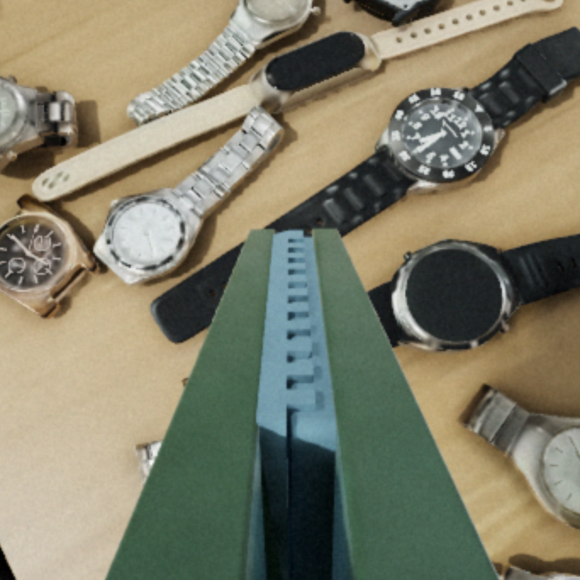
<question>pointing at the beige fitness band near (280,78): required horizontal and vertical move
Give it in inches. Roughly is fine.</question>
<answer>left by 0 inches, then up by 1 inch</answer>
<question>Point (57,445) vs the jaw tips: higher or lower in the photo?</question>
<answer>lower</answer>
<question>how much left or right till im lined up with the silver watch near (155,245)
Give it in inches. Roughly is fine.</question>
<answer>left by 2 inches</answer>
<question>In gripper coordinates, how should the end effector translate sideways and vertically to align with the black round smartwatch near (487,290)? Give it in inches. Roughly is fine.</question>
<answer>right by 3 inches, then down by 2 inches</answer>
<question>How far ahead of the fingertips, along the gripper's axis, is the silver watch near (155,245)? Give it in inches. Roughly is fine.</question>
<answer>6 inches</answer>
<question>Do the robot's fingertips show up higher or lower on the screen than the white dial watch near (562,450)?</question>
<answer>higher</answer>
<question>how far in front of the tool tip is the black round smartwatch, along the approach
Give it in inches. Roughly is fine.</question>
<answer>5 inches</answer>
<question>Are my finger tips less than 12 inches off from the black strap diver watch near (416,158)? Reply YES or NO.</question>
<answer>YES</answer>
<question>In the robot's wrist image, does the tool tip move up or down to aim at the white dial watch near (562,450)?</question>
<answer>down</answer>
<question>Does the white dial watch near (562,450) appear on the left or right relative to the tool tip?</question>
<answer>right</answer>
